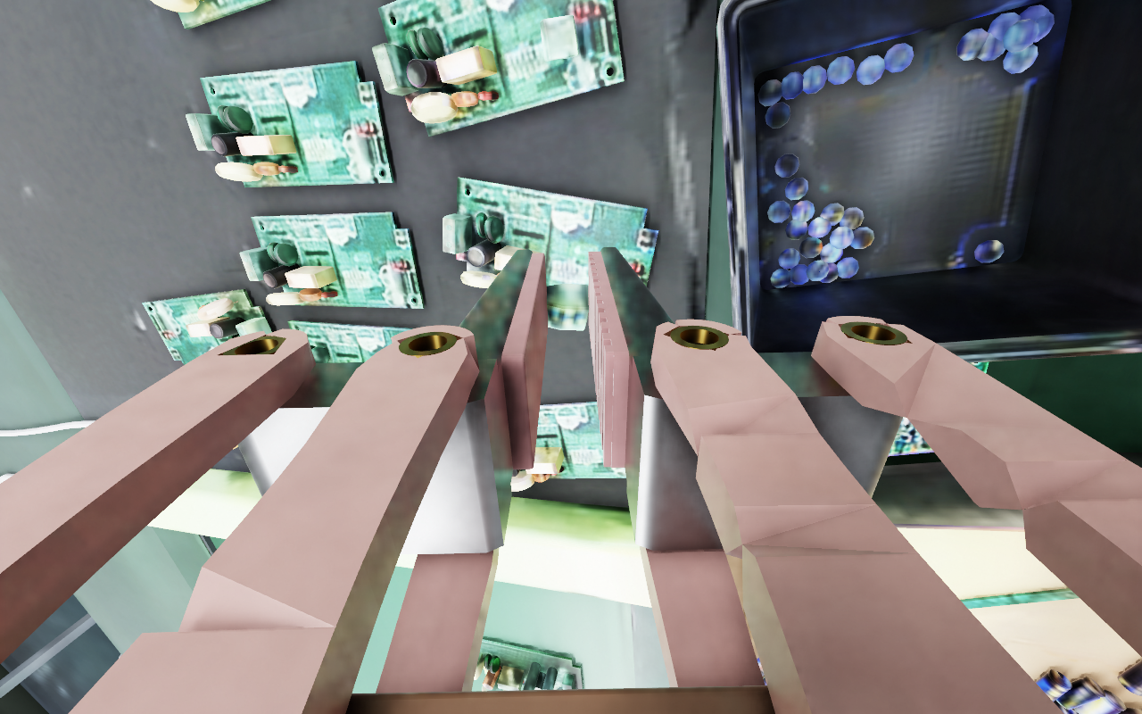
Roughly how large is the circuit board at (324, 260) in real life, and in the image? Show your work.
True size ≈ 8.7 cm
Edge pixels: (242, 260), (415, 260)
Apparent size = 415 - 242 = 173 px
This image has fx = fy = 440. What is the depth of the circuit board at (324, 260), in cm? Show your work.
Depth = focal length · true size / apparent size = 440 · 8.7 / 173 = 22.1 cm
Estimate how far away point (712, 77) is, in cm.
15.1
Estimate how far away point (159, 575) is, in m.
0.422
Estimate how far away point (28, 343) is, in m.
0.318
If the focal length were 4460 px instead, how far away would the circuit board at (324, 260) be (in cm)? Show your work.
Depth = focal length · true size / apparent size = 4460 · 8.7 / 173 = 224.3 cm
